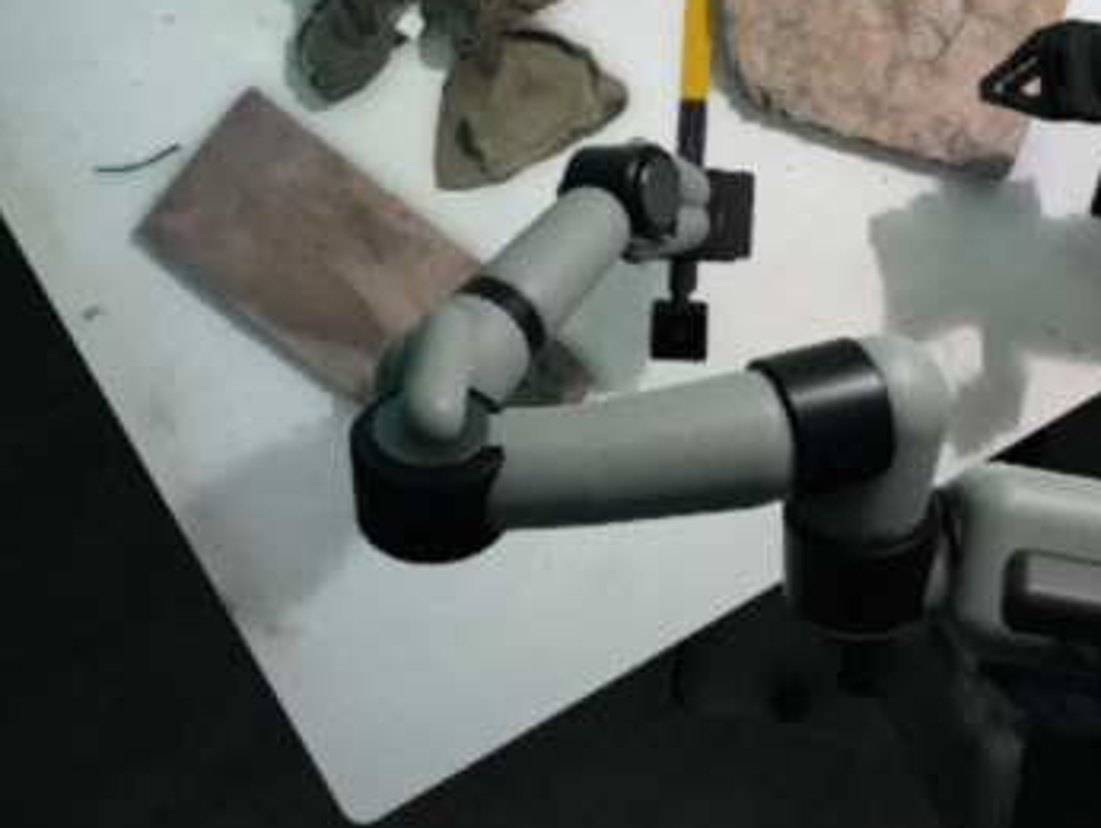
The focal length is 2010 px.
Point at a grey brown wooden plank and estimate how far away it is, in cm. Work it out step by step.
Pixel: (252, 243)
Edge pixels: (251, 321), (365, 173)
Size in the image = √((365 - 251)² + (321 - 173)²) = 187 px
Actual size ≈ 14.9 cm
Distance = focal length · actual size / size in the image = 2010 · 14.9 / 187 = 160.2 cm
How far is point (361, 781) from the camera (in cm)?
161.4
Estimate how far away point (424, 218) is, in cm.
161.2
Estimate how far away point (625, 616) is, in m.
1.627
